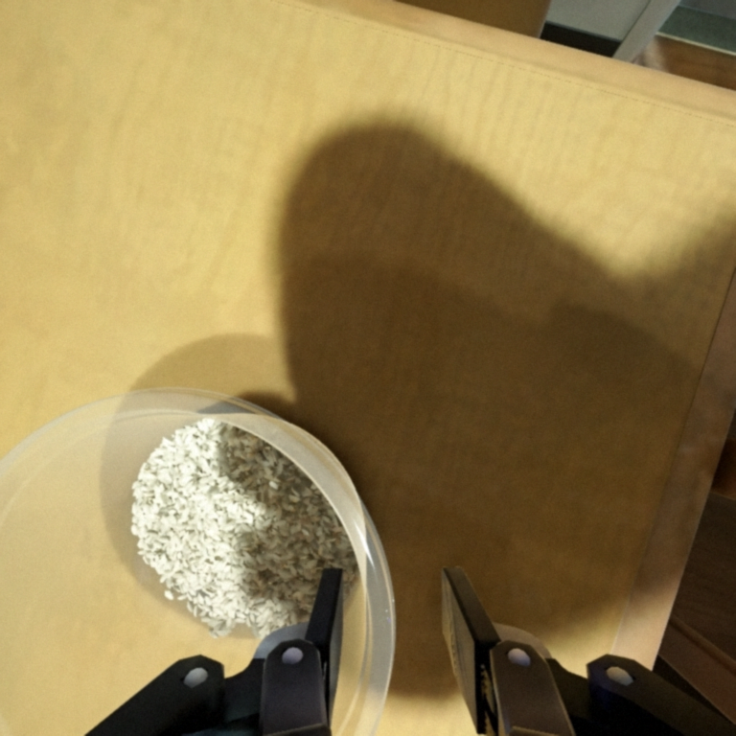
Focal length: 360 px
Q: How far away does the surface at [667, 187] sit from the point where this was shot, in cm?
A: 17.7 centimetres
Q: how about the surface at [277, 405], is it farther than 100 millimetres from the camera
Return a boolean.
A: True
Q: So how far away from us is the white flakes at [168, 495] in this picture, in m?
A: 0.169 metres
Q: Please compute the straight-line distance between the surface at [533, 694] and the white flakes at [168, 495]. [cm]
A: 16.0 centimetres
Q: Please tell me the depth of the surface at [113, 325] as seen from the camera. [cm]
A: 19.0 centimetres
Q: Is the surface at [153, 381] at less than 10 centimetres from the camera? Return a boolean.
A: False
